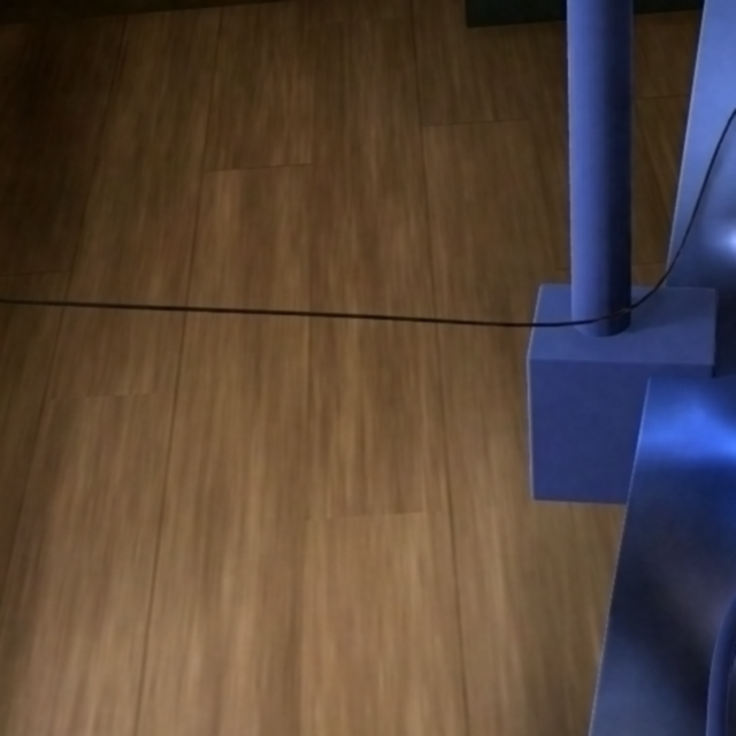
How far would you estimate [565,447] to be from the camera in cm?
83.9

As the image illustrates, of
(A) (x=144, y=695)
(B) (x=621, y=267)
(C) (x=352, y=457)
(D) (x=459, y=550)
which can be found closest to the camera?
(B) (x=621, y=267)

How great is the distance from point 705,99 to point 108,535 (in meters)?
1.110

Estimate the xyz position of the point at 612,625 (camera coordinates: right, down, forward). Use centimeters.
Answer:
(8.8, 9.3, 68.7)

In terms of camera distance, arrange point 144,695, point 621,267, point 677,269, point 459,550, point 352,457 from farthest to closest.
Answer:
point 352,457
point 459,550
point 144,695
point 677,269
point 621,267

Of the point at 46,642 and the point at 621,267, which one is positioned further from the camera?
the point at 46,642

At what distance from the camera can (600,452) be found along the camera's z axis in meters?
0.837

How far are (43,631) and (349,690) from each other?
12.54 inches

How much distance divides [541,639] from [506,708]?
96mm

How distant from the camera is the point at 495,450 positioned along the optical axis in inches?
80.55

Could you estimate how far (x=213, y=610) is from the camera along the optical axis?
186.8 cm

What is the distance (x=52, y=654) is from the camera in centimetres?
183.2

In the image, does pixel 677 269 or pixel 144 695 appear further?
pixel 144 695

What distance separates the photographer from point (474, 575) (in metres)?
1.882

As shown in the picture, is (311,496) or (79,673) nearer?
(79,673)

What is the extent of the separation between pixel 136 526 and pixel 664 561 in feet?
4.342

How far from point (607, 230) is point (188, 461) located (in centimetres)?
132.0

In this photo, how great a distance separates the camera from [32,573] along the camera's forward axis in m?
1.934

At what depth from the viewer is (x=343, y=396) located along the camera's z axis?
7.048 feet

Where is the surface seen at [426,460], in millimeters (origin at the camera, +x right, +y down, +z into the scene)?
(62, 100, 2040)

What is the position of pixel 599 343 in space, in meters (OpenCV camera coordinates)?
(0.100, -0.011, 0.819)

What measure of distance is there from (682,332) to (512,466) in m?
1.206

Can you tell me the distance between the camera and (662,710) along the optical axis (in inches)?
25.60
